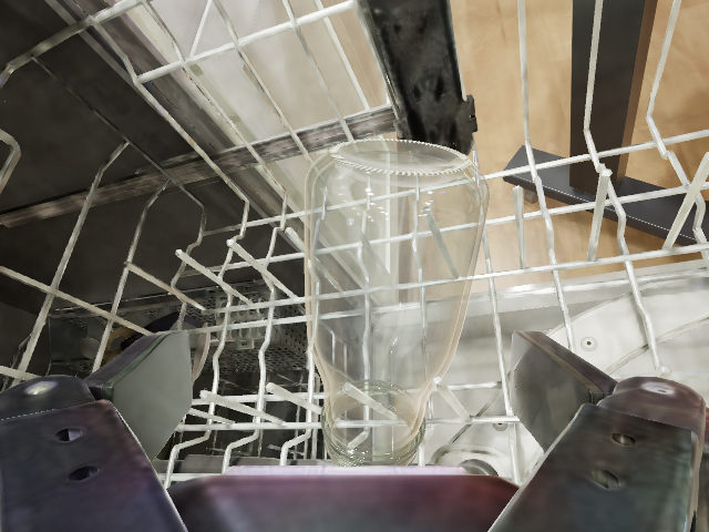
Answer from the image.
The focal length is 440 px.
Input: Say the depth of point [39, 305]. I need it in metres. Just the number.
Output: 0.748
Input: Say the depth of the clear glass container at pixel [370, 348]. I need it in metres. Just the number.
Output: 0.179
Input: Say the depth of the dishwasher rack at pixel [427, 42]. I need it in metres. Just the number.
Output: 0.271
Input: Say the depth of point [17, 300]. I need it in metres. Just the number.
Output: 0.734
Input: Say the depth of point [147, 318]. I need it in metres. Just the number.
Output: 0.732
Input: Say the depth of point [701, 356]. I need it in metres. Just the number.
Output: 0.566
Input: If I'm looking through this camera, how far away is point [8, 68], in metres? Just the number.
Output: 0.296
